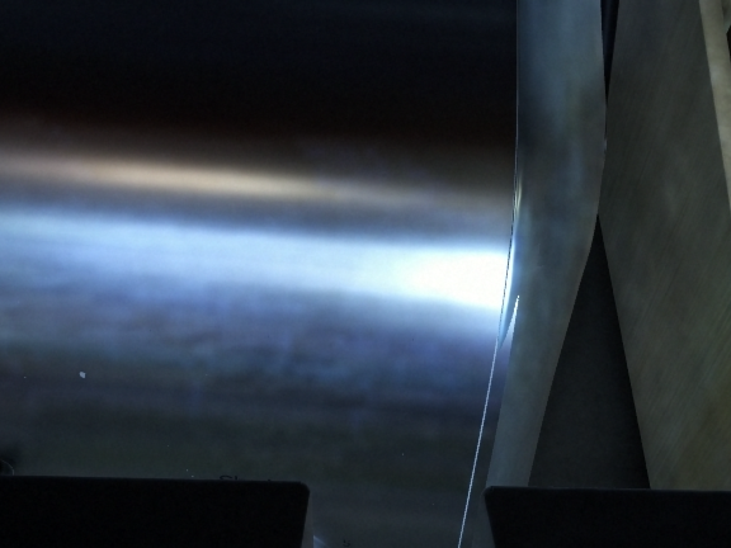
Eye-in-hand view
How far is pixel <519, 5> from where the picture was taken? Around 0.206 meters.
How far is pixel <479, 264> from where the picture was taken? Around 0.191 meters.
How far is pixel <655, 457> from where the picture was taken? Around 0.362 meters.
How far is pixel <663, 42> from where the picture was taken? Around 0.360 meters.
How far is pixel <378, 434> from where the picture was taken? Around 0.211 meters.
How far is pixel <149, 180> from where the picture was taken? Around 0.191 meters.
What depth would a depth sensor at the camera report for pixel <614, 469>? 0.379 meters from the camera.
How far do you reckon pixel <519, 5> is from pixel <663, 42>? ~0.172 meters
